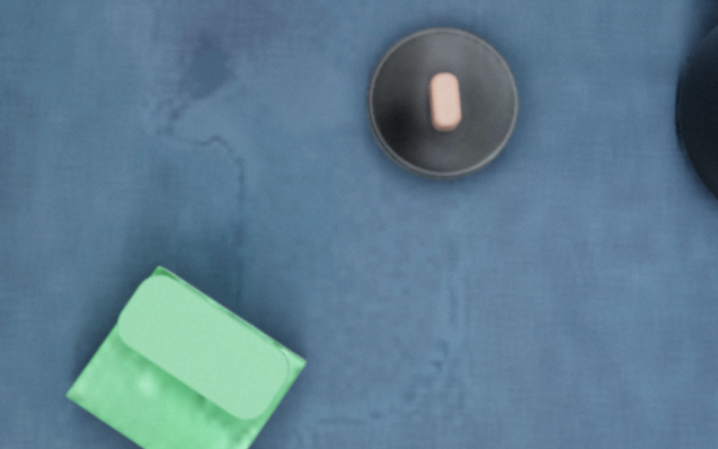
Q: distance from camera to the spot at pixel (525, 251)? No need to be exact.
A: 49 centimetres
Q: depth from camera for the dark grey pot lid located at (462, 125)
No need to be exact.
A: 49 centimetres
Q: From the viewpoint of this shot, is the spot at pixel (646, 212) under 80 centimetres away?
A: yes
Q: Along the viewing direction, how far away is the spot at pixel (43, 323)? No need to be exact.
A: 48 centimetres
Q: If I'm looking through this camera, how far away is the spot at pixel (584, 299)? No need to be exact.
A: 49 centimetres
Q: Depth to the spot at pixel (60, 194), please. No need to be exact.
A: 48 centimetres
